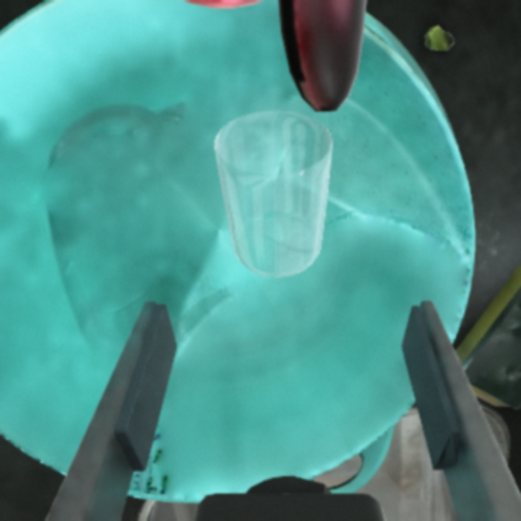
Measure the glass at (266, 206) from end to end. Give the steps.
Physical size ≈ 8.6 cm
Edge pixels: (260, 274), (276, 110)
Size in the image = sqrt((276 - 260)^2 + (274 - 110)^2) = 165 px
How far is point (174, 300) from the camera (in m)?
0.26
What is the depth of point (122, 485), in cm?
10.5
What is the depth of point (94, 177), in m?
0.22
